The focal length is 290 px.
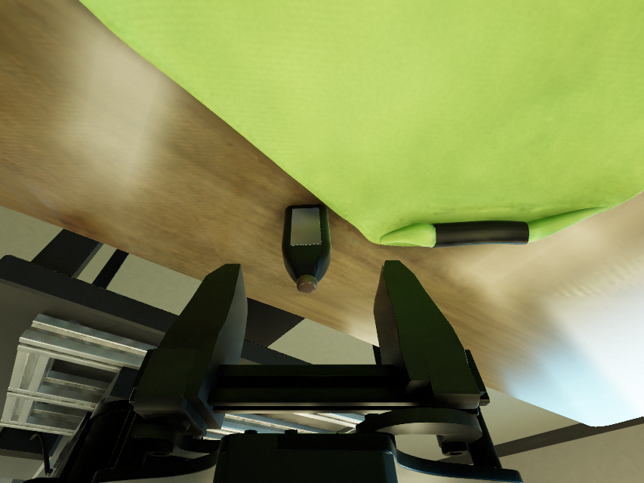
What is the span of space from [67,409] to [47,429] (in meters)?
0.023

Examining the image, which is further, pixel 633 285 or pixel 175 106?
pixel 633 285

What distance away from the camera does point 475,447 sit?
0.246 ft

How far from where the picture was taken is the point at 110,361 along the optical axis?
0.711ft

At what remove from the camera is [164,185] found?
0.445 feet

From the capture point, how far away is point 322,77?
108mm

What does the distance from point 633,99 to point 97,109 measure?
0.212 meters

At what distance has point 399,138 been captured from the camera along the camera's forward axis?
0.410 ft

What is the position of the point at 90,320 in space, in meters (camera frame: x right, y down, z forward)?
(-0.178, 0.061, 0.218)

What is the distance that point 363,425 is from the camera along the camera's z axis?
2.81 inches

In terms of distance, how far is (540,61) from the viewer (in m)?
0.109

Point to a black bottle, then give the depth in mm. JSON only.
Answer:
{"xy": [300, 260], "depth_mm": 117}

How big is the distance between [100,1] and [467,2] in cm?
11.5

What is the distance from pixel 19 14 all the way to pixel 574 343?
380mm

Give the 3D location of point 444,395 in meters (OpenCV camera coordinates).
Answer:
(0.030, 0.038, 0.072)

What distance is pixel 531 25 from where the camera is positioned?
101 mm

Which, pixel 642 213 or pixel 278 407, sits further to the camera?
pixel 642 213

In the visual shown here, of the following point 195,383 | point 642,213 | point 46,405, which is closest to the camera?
point 195,383
